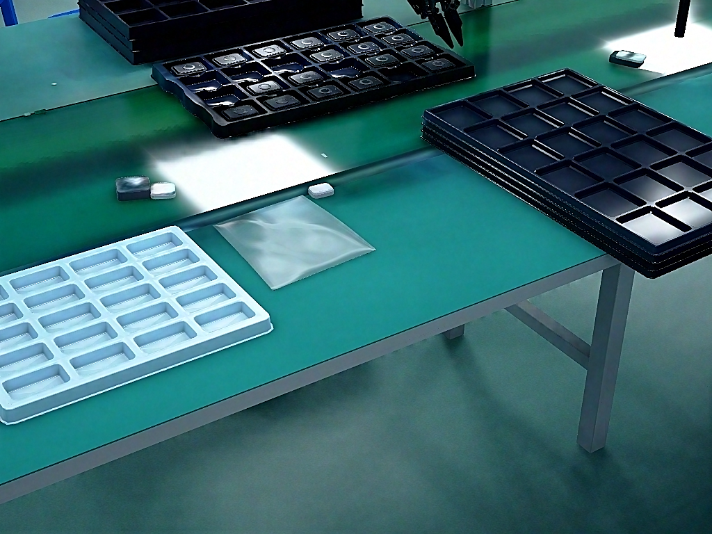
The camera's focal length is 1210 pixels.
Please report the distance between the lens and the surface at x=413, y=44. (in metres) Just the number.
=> 2.02
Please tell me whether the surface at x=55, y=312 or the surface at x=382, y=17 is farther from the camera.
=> surface at x=382, y=17
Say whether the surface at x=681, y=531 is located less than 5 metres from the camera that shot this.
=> Yes.
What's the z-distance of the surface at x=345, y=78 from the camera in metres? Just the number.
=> 1.90
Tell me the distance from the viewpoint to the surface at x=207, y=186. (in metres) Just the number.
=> 1.63
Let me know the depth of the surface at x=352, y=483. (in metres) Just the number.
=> 2.23
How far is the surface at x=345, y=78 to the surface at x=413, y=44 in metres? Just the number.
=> 0.18
